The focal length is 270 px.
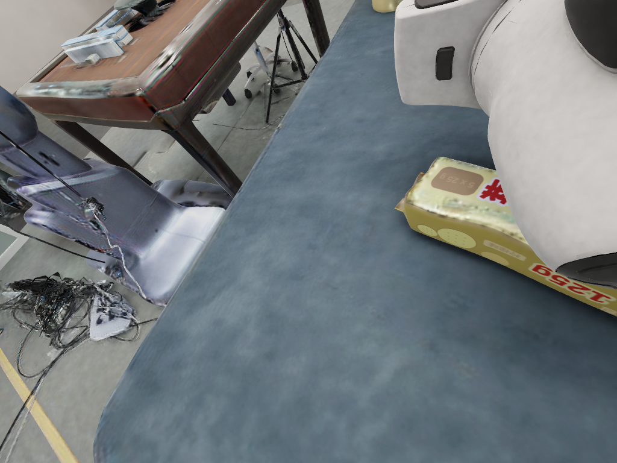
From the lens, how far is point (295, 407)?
22.3cm

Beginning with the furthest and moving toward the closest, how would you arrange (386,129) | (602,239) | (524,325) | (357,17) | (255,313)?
(357,17), (386,129), (255,313), (524,325), (602,239)

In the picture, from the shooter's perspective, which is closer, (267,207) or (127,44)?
(267,207)

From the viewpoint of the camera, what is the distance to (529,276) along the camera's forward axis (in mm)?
206

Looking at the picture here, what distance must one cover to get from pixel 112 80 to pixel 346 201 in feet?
2.88

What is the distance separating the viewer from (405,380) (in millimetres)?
207

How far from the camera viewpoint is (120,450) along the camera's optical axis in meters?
0.26

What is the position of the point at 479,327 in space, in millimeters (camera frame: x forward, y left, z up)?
(208, -133, -75)

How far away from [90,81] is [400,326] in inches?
44.71

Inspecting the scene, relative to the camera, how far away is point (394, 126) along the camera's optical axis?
1.119 feet

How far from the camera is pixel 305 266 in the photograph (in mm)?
285

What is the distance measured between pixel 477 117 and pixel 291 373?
33.5 centimetres

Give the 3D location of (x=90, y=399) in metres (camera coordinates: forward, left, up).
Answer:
(1.193, 0.974, -0.748)

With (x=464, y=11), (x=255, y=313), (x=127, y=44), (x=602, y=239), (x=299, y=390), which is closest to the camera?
(x=602, y=239)

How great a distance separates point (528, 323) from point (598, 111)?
17.1 cm

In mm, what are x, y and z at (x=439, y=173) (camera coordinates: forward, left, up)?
(231, -113, 50)

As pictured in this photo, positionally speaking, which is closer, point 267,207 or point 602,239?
point 602,239

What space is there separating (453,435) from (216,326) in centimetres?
22.6

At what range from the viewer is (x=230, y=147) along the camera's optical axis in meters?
1.79

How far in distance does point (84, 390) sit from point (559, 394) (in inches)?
67.20

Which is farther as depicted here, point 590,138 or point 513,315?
point 513,315

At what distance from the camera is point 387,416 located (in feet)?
0.66

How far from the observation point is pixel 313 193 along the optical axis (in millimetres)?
332
